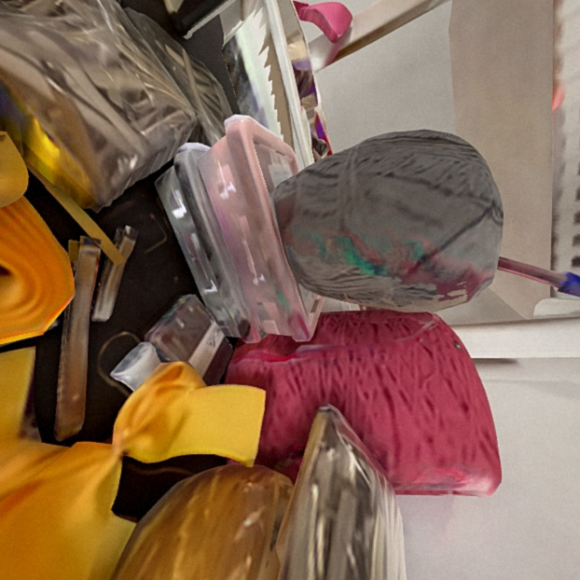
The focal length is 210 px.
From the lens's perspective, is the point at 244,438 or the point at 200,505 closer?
the point at 200,505

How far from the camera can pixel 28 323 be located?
0.068 m

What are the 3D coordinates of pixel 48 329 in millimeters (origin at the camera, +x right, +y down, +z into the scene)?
(-89, 13, 79)

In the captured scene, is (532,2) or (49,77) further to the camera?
(532,2)

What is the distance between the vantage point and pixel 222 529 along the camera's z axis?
0.286 feet

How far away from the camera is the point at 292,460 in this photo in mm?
133

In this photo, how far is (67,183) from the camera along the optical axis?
0.263 feet

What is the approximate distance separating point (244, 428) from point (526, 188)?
271mm

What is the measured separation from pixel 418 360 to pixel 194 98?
0.794 ft

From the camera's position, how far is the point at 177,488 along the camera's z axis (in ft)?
0.356

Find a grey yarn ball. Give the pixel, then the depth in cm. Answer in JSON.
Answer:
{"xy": [441, 235], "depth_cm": 8.1}

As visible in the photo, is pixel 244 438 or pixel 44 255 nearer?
pixel 44 255

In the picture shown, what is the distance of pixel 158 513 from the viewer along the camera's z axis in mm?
99

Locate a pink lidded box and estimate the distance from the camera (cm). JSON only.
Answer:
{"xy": [232, 198], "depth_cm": 10.7}

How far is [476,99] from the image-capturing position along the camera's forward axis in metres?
0.197

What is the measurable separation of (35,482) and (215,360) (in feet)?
0.259

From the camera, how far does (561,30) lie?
10.8 centimetres

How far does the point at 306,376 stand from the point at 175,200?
13.2 centimetres

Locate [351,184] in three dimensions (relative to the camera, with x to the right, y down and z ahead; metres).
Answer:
(0.027, -0.049, 0.089)
